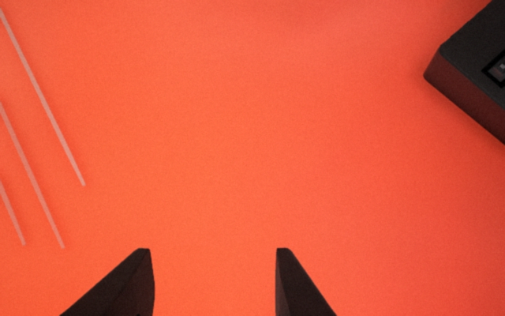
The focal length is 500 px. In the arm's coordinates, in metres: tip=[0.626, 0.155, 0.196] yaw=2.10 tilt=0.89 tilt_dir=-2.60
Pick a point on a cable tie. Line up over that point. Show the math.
Cable tie: at (78, 172)
Spot straight below the gripper: (238, 303)
Error right in the image ≈ -0.077 m
Error up in the image ≈ 0.061 m
Image right, in the arm's axes = (cos(yaw), sin(yaw)) = (cos(2.10), sin(2.10)) = (-0.505, 0.863)
Image up, in the arm's axes = (-sin(yaw), cos(yaw)) = (-0.863, -0.505)
Move = error right × image right + error up × image up = -0.077 × (-0.505, 0.863) + 0.061 × (-0.863, -0.505) = (-0.014, -0.097) m
Target = tip + move = (0.626, 0.155) + (-0.014, -0.097) = (0.612, 0.058) m
Distance to move = √((-0.014)² + (-0.097)²) = 0.098 m
Lined up before the move (within 0.02 m)? 0.098 ≥ 0.02, so no
